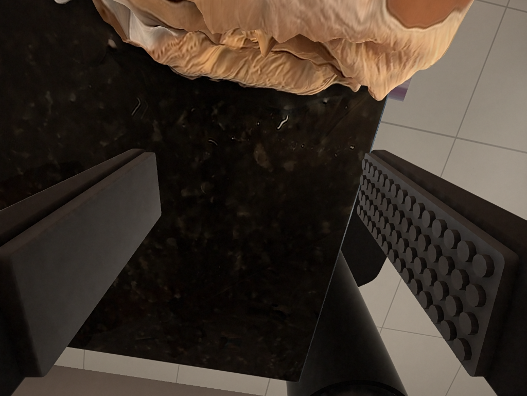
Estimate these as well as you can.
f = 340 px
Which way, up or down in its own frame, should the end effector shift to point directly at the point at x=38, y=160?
down
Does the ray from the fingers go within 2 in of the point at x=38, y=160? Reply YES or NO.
NO
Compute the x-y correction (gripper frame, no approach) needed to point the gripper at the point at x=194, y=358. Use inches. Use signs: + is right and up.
(-2.1, -7.1)
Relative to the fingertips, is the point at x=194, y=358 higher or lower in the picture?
lower
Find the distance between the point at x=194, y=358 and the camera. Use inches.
10.7
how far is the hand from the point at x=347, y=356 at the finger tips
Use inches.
15.7
